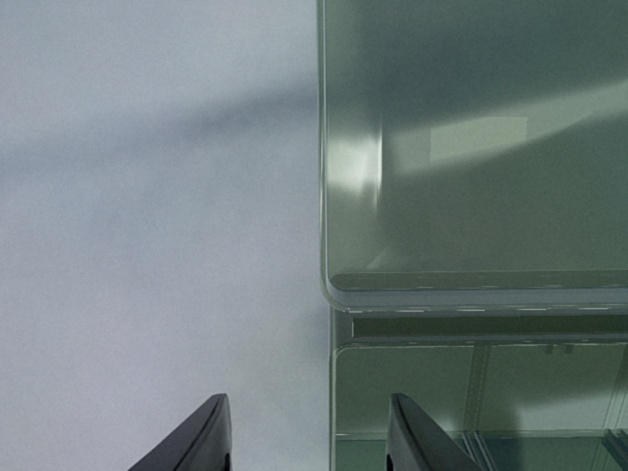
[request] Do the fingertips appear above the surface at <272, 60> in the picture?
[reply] no
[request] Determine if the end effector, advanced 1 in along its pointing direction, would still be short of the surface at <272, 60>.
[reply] yes
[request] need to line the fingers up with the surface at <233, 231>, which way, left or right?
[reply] left
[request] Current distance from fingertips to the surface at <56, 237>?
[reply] approx. 3.5 in
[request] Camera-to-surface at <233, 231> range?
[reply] approx. 4.8 in
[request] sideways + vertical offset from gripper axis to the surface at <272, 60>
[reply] left by 0.3 in and up by 3.0 in
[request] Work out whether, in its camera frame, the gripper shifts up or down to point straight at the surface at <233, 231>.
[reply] up
